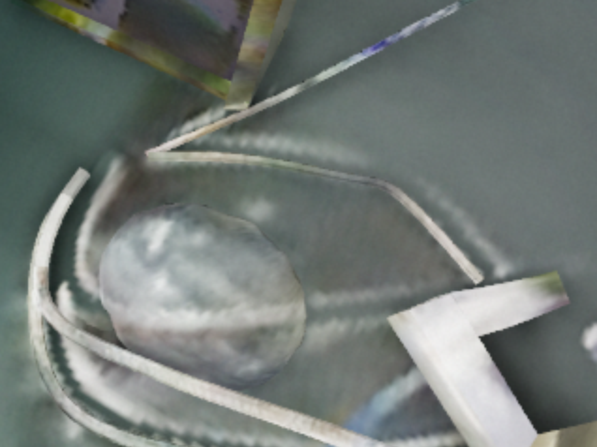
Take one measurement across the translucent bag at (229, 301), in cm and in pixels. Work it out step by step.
Actual size: about 10.2 cm
Edge pixels: (101, 256), (305, 328)
Size in the image = sqrt((305 - 101)^2 + (328 - 256)^2) = 216 px
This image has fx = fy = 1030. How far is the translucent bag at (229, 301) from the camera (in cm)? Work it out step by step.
Distance = focal length * actual size / size in the image = 1030 * 10.2 / 216 = 48.6 cm
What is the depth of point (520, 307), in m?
0.468
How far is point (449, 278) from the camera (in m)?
0.506
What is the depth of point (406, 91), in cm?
53.4
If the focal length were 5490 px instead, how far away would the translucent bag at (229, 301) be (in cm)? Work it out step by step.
Distance = focal length * actual size / size in the image = 5490 * 10.2 / 216 = 259.2 cm
